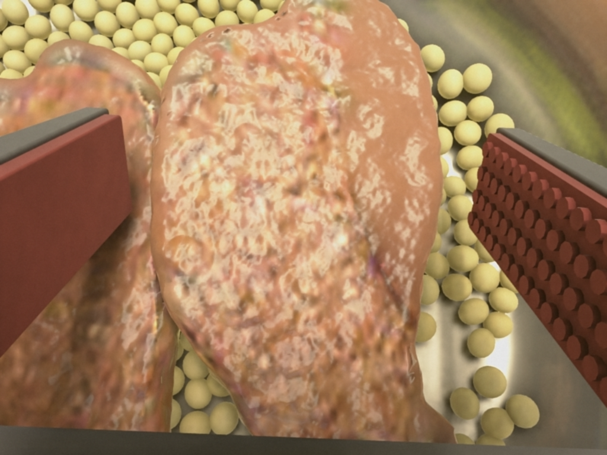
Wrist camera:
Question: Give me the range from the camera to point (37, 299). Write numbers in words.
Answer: sixty-six millimetres

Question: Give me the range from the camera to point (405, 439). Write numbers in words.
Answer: ninety-eight millimetres

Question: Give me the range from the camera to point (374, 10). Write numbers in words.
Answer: one hundred eighteen millimetres

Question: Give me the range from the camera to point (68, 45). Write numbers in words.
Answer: one hundred twenty millimetres

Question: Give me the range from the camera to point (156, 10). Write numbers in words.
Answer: one hundred thirty-six millimetres

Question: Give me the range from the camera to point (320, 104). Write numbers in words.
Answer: one hundred eleven millimetres

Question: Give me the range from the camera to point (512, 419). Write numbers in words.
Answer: one hundred nine millimetres

